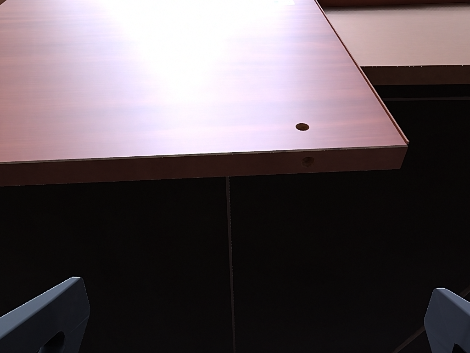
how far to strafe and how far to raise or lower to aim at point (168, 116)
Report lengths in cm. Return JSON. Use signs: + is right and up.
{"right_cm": -5.3, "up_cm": 1.0}
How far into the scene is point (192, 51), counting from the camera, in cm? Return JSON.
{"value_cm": 29.9}
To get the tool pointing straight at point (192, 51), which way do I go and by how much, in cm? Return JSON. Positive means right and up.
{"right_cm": -5.1, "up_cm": 3.5}
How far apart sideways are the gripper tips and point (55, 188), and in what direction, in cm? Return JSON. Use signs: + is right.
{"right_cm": -24.5}
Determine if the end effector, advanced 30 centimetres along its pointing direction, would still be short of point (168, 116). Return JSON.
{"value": false}
